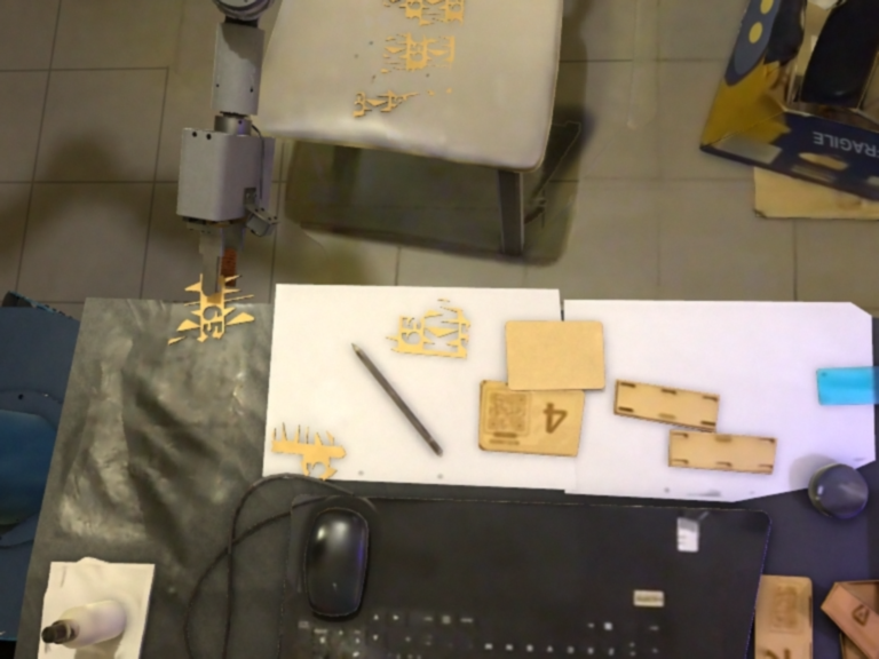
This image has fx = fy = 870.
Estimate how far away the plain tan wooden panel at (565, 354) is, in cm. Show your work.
Real size ≈ 9.6 cm
Edges: (507, 356), (604, 354)
Apparent size = √((604 − 507)² + (356 − 354)²) = 97 px
Distance from the camera = focal length × real size / apparent size = 870 × 9.6 / 97 = 86.1 cm
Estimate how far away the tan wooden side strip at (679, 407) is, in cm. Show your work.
Real size ≈ 9.9 cm
Edges: (614, 397), (717, 413)
Apparent size = √((717 − 614)² + (413 − 397)²) = 104 px
Distance from the camera = focal length × real size / apparent size = 870 × 9.9 / 104 = 82.8 cm
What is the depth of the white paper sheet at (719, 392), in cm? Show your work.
Real size ≈ 19.6 cm
Edges: (719, 301), (719, 500)
Apparent size = 500 − 301 = 199 px
Distance from the camera = focal length × real size / apparent size = 870 × 19.6 / 199 = 85.7 cm
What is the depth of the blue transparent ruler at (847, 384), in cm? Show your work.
Real size ≈ 3.6 cm
Edges: (847, 367), (847, 404)
Apparent size = 404 − 367 = 37 px
Distance from the camera = focal length × real size / apparent size = 870 × 3.6 / 37 = 84.6 cm
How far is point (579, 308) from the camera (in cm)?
88.5
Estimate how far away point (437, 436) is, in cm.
87.0
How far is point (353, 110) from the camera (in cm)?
129.9
